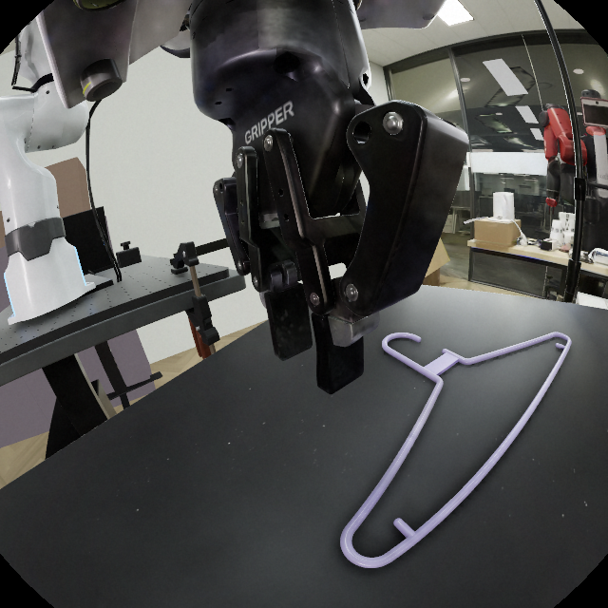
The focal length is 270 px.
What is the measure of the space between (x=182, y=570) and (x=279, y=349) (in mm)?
156

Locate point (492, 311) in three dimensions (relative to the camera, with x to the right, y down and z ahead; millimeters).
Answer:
(306, 12, 366)

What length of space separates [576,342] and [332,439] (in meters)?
0.361

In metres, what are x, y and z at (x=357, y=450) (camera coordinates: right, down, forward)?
(0.041, 0.112, 0.184)

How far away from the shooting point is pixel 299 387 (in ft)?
0.878

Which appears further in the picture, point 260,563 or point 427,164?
point 260,563

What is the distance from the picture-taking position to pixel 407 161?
0.050 meters

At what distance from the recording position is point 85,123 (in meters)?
0.299

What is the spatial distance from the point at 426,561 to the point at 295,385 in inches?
8.07

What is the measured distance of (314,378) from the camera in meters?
0.279

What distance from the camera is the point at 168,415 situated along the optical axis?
0.768ft

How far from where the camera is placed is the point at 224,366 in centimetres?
31.6

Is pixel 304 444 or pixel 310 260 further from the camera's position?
pixel 304 444

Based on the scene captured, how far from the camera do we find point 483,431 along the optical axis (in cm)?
17.2

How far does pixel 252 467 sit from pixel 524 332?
0.376m

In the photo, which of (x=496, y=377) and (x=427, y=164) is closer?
(x=427, y=164)

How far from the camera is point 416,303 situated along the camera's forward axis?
0.431 m
